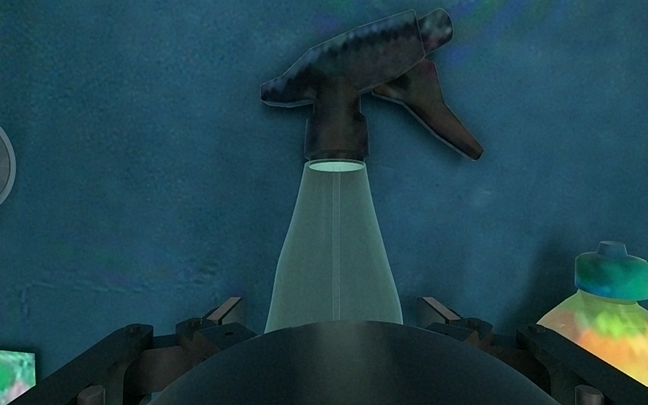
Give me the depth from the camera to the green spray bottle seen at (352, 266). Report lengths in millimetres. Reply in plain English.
From the look of it, the green spray bottle seen at (352, 266) is 124 mm from the camera.

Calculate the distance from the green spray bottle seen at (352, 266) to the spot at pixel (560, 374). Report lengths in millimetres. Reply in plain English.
The green spray bottle seen at (352, 266) and the spot at pixel (560, 374) sit about 69 mm from each other.

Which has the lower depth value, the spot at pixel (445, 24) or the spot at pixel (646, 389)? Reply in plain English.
Of the spot at pixel (445, 24) and the spot at pixel (646, 389), the one in front from the camera's view is the spot at pixel (646, 389).

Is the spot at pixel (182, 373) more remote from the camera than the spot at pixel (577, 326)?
no

